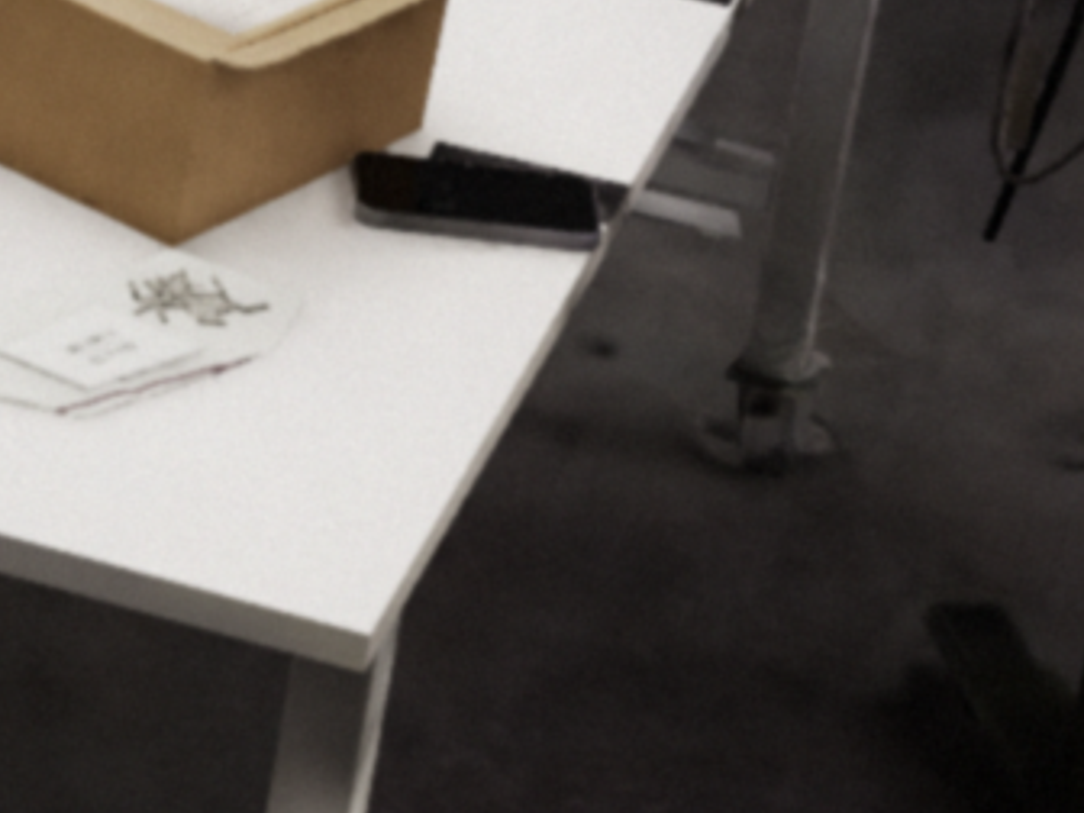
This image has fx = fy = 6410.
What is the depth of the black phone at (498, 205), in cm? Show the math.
Physical size ≈ 14.0 cm
Endpoints: (348, 187), (599, 217)
Size in pixels = sqrt((599 - 348)^2 + (217 - 187)^2) = 253 px
Distance = focal length * physical size / size in pixels = 6410 * 14.0 / 253 = 354.7 cm
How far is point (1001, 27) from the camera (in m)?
5.792
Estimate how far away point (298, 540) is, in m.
3.204
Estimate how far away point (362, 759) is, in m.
3.316
